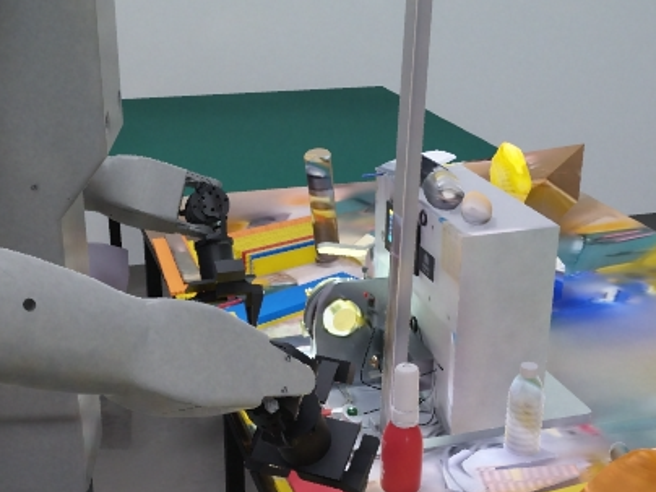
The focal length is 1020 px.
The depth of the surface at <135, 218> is 1.58 meters.
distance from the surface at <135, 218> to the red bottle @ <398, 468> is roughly 0.56 meters
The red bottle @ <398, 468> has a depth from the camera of 1.39 meters.
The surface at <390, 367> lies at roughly 1.47 meters from the camera.
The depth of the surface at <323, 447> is 1.04 meters.
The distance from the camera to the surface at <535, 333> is 1.52 meters.
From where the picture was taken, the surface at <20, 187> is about 1.21 meters away.
